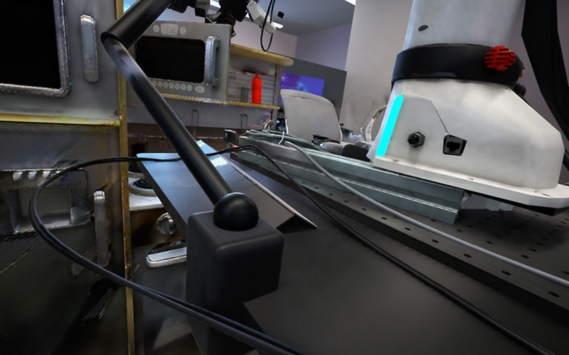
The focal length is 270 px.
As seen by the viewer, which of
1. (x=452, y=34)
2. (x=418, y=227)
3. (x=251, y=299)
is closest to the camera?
(x=251, y=299)

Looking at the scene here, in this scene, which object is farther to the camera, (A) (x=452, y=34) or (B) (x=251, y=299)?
(A) (x=452, y=34)

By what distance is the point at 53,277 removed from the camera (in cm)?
53.8

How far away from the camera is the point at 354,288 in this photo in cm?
17.5

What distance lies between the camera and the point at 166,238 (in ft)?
2.119

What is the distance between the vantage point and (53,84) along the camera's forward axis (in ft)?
1.500

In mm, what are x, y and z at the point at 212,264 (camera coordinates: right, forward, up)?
(-36, 136, -44)

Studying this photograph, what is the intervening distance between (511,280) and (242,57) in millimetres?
1020

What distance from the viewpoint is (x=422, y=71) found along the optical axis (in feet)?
0.990

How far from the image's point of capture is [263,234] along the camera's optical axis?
0.496 feet

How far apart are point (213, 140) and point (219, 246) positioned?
3.165ft

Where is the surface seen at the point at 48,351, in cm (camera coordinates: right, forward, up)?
(-50.1, 57.0, -37.1)

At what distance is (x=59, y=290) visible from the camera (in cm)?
55.1

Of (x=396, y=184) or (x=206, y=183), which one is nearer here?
(x=206, y=183)

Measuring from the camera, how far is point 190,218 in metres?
0.164

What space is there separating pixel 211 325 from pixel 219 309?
1.0cm

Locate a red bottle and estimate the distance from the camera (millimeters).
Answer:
(255, 82), 951 millimeters

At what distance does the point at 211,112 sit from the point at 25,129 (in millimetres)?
582
